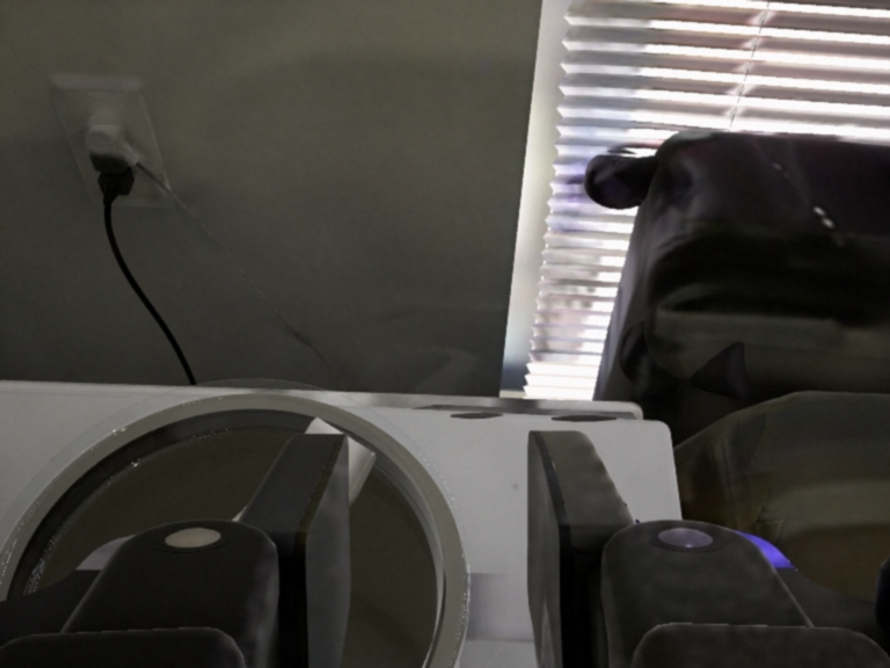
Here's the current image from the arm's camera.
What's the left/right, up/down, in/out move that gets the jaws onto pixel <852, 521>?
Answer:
right: 15.1 cm, then down: 7.9 cm, then forward: 22.2 cm
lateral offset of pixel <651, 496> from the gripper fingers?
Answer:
right: 6.7 cm
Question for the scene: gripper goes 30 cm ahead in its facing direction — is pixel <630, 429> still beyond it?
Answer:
no
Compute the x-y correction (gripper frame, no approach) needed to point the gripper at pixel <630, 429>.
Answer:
right: 6.4 cm, then down: 3.9 cm
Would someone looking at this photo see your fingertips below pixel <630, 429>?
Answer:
yes
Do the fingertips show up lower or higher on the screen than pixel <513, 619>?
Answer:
higher
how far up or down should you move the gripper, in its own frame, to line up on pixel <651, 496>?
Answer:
down: 5.6 cm
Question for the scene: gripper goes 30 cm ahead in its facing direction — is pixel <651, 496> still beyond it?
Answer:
no
